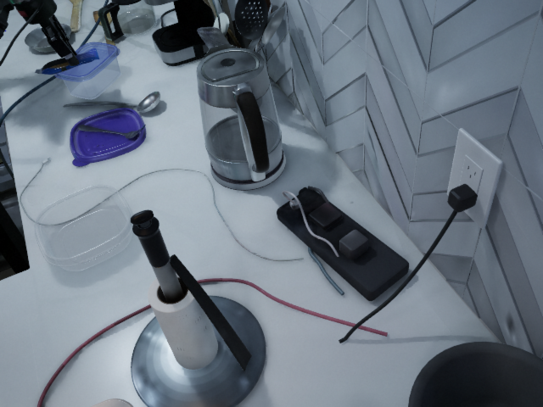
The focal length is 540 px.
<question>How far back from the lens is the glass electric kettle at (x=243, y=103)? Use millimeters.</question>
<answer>910 mm</answer>
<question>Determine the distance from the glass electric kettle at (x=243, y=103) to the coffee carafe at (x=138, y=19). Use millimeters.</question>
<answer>762 mm</answer>
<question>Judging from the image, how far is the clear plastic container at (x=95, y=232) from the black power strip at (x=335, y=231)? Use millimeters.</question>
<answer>460 mm</answer>
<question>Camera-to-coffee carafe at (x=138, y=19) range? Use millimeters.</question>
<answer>1508 mm</answer>
